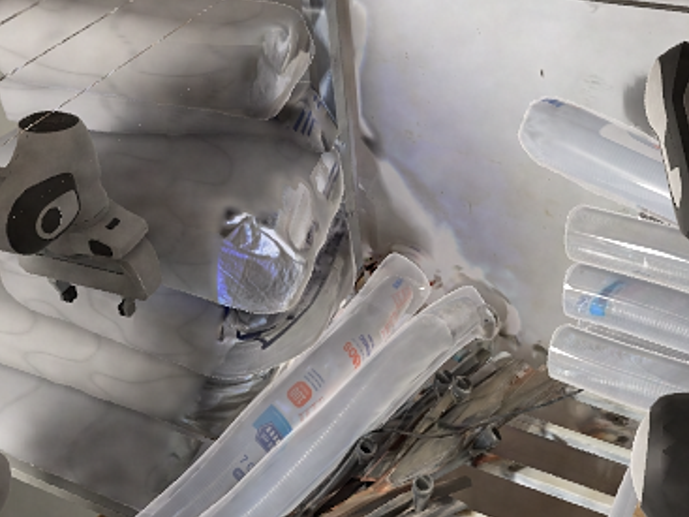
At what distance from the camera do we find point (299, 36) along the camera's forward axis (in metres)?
1.706

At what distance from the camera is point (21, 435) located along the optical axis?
1890mm

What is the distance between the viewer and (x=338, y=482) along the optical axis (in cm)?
172.8

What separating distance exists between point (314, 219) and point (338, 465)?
341mm

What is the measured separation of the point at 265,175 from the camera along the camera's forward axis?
174.6 cm

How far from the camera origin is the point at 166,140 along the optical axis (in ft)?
6.070

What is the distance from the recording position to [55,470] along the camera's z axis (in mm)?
1848

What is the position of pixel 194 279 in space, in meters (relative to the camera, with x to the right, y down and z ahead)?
(-0.202, 0.026, 1.714)

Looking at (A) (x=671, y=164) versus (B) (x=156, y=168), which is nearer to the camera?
(A) (x=671, y=164)

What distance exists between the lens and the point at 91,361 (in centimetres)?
190.4

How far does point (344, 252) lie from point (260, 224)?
23.0 centimetres

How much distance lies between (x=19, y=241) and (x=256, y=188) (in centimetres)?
36.7

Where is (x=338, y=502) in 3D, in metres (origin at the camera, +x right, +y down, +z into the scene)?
(-0.004, 0.340, 1.765)

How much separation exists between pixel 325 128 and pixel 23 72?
1.448ft

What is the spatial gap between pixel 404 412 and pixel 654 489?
954 mm

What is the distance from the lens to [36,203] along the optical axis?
1.458m

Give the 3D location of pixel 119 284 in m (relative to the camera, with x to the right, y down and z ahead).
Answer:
(-0.284, 0.031, 1.619)

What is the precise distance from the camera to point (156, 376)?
6.047 feet

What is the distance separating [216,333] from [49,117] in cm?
39.6
